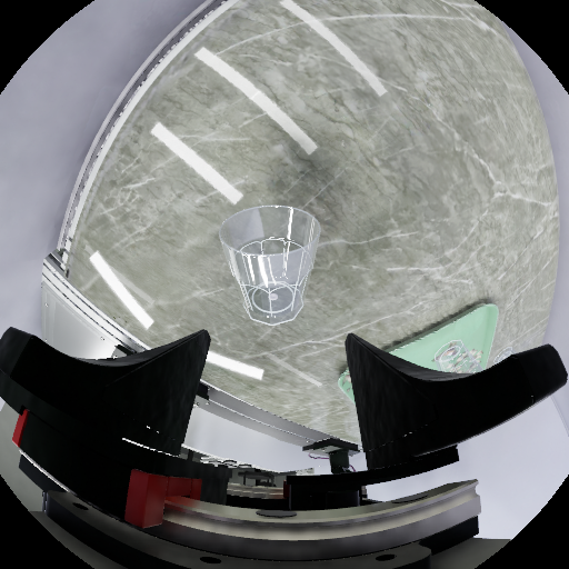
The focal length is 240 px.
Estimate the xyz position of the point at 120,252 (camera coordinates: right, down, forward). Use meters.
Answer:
(-0.207, -0.040, 0.246)

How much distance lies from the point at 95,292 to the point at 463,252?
532 millimetres

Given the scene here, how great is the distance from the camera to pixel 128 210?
216mm

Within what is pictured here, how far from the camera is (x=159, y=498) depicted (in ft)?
0.058

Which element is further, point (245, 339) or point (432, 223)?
point (245, 339)

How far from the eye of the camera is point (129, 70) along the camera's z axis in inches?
5.38

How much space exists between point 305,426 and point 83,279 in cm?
58.4

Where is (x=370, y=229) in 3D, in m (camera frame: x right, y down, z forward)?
(0.090, -0.058, 0.231)

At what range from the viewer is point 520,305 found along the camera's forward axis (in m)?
0.297

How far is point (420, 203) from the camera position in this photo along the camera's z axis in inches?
8.30

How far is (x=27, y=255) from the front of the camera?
18.9 cm

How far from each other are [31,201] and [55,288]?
210mm

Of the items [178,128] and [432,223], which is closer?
[178,128]

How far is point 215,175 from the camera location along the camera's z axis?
20.0 centimetres

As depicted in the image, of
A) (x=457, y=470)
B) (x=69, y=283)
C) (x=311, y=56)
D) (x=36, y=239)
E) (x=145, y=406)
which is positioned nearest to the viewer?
(x=145, y=406)

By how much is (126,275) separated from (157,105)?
213 millimetres

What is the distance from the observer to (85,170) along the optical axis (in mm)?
210
